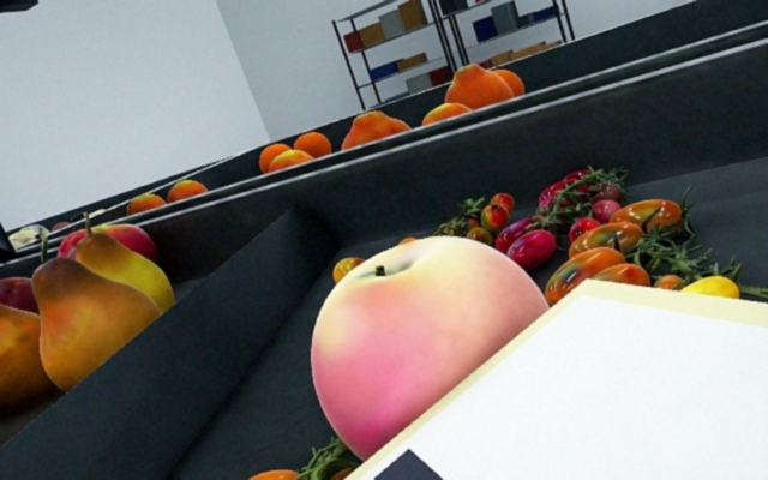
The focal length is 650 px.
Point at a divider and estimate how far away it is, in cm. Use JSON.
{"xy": [135, 399], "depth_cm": 30.0}
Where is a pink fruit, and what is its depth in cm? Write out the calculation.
Pixel: (388, 329)
Edges: (319, 398), (497, 250)
Apparent size = sqrt((497 - 319)^2 + (398 - 250)^2) = 231 px
Actual size: about 7.2 cm
Distance = focal length * actual size / apparent size = 650 * 7.2 / 231 = 20.3 cm
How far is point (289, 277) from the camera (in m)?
0.482
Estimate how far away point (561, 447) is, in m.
0.131
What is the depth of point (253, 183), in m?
0.743
